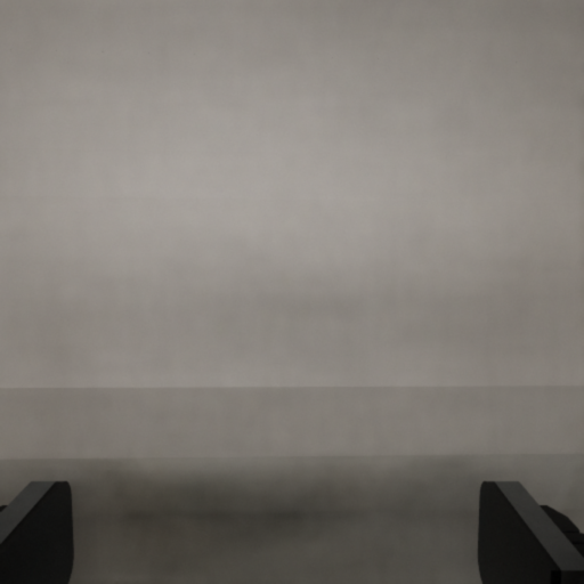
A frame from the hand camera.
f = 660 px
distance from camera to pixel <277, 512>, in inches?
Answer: 6.5 in
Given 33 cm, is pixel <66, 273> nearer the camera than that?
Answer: yes
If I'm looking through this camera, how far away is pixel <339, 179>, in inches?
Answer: 6.2 in
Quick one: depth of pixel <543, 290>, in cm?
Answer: 16.0 cm
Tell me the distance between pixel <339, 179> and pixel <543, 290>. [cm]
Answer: 5.7 cm
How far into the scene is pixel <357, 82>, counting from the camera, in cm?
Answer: 15.6 cm
